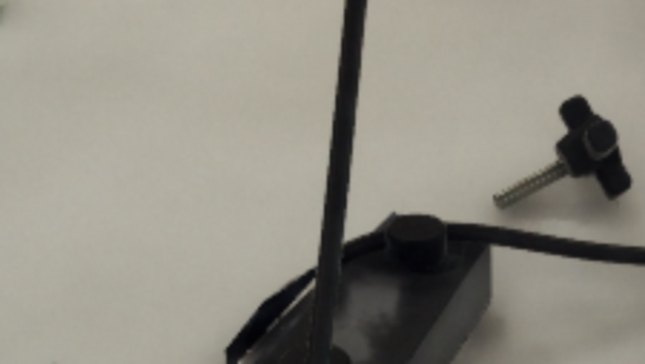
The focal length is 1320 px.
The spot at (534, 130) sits 51.4 cm from the camera.
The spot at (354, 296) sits 37.3 cm from the camera.
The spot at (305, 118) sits 53.3 cm from the camera.
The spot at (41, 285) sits 43.1 cm from the camera.
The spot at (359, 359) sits 34.6 cm from the camera.
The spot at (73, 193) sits 48.7 cm from the camera.
